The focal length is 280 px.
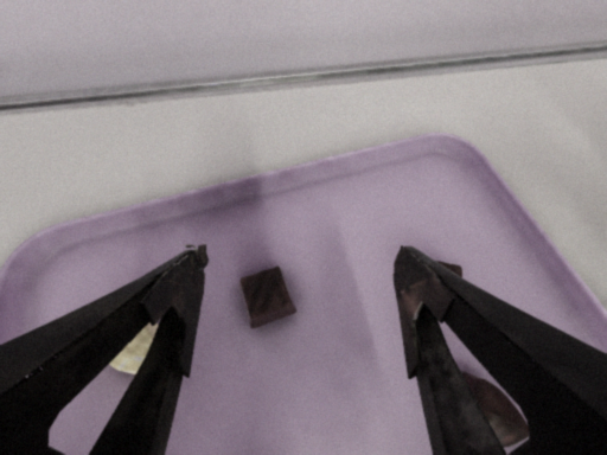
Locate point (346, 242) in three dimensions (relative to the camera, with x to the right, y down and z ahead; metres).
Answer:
(0.028, 0.009, 0.177)

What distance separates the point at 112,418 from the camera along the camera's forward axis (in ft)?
0.242

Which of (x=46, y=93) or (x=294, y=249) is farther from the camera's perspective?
(x=46, y=93)

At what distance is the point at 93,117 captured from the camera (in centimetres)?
21.6

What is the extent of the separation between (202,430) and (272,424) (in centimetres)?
3.3

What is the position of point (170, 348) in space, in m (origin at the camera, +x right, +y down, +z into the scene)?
(-0.040, 0.036, 0.083)

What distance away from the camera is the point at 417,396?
14.1 cm

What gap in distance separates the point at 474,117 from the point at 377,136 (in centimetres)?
9.0

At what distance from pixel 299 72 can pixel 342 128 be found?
100 millimetres

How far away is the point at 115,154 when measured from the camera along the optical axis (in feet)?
0.662

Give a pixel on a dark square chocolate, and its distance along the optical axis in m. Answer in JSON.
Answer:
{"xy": [273, 303], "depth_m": 0.142}

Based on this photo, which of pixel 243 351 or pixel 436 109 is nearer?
pixel 243 351

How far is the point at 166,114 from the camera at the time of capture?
0.221 meters

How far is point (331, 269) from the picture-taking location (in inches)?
6.64

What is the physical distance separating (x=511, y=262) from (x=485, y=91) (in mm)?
167

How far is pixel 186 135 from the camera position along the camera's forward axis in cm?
21.3

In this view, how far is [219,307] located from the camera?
15.6 cm

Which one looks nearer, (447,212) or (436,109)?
(447,212)
